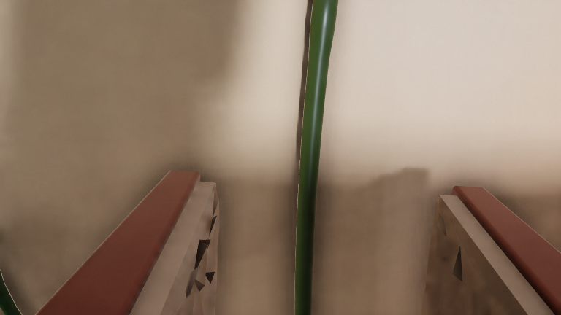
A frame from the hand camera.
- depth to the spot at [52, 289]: 8.9 centimeters
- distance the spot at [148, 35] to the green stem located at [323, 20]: 2.3 centimeters
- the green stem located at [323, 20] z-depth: 7.5 centimeters
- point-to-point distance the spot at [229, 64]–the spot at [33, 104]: 2.7 centimeters
